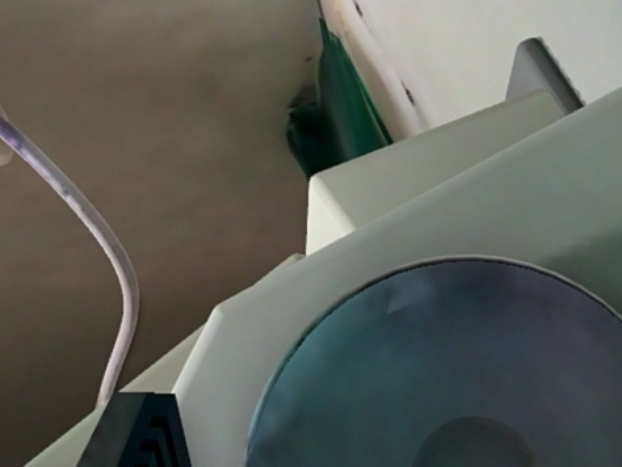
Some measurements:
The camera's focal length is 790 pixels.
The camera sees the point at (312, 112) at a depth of 86 centimetres.
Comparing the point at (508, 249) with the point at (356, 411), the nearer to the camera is the point at (356, 411).
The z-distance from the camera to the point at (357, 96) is 66 centimetres.
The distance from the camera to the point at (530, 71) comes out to 23 centimetres.
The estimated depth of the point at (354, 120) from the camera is 68 centimetres.
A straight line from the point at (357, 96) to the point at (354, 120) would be 3 centimetres long.
